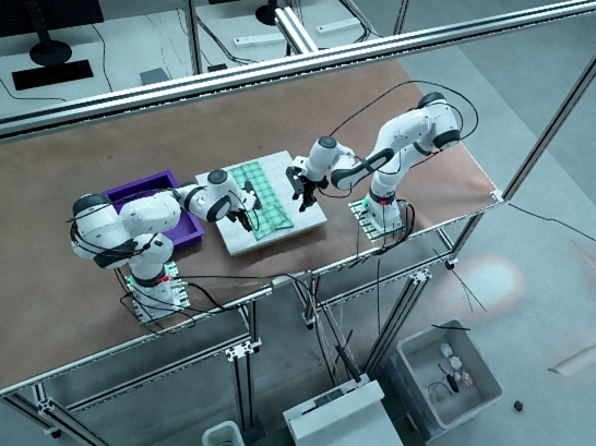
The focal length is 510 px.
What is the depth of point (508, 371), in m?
2.909
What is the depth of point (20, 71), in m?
2.552
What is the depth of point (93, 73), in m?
2.649
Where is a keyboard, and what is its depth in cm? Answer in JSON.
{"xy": [24, 83], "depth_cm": 252.2}
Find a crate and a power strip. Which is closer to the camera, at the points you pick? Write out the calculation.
Crate: at (419, 373), depth ≈ 261.0 cm
Power strip: at (248, 43), depth ≈ 292.7 cm
Comparison: 261.0 < 292.7
Closer: crate
